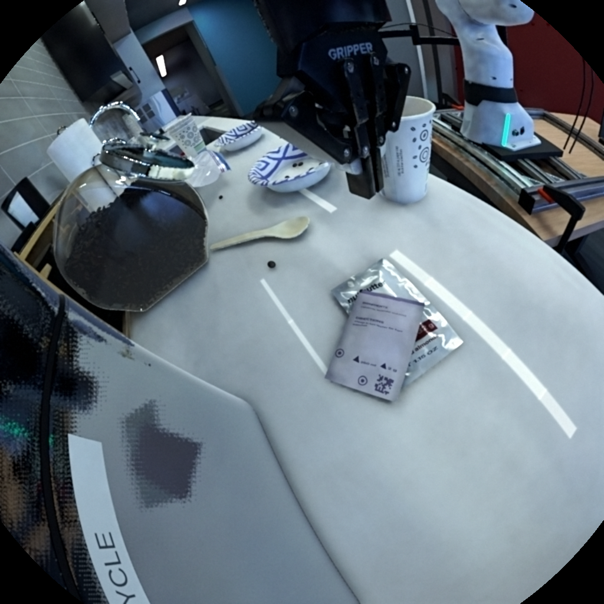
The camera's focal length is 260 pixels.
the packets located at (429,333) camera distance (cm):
18.2
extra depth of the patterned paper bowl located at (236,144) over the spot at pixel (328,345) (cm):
32.7
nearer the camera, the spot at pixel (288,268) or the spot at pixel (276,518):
spot at pixel (276,518)
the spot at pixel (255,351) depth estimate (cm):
23.0
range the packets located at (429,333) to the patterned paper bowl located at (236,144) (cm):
60.5
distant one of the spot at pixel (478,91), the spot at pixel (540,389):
spot at pixel (478,91)
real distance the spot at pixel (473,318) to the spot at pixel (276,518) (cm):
20.5
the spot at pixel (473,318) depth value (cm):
18.1
